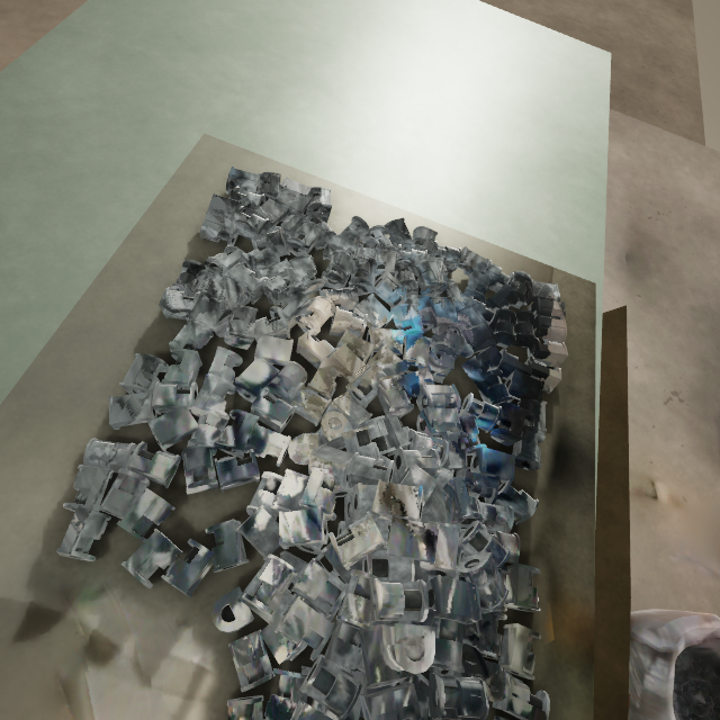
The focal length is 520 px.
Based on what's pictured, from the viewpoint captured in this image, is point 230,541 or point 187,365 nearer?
point 230,541

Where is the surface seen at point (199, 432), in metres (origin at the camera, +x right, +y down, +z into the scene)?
(-0.152, 0.069, 0.498)

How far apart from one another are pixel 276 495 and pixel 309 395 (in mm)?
114

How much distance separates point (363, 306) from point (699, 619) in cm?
104.1

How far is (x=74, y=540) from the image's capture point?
433 mm

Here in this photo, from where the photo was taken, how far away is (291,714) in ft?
1.307

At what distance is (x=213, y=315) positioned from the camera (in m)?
0.554

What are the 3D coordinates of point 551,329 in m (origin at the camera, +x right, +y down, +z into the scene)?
(0.238, -0.038, 0.651)

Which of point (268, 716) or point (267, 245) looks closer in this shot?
point (268, 716)

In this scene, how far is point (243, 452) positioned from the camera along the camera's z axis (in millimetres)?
503

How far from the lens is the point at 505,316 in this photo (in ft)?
2.125

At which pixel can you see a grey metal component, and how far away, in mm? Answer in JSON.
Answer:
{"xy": [398, 595], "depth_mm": 377}

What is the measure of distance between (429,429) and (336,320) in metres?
0.158

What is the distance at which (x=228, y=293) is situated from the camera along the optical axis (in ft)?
1.894

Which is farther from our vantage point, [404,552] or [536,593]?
[536,593]

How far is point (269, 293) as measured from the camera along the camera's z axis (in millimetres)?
597

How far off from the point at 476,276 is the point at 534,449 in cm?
22.8

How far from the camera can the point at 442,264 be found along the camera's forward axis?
0.668 m
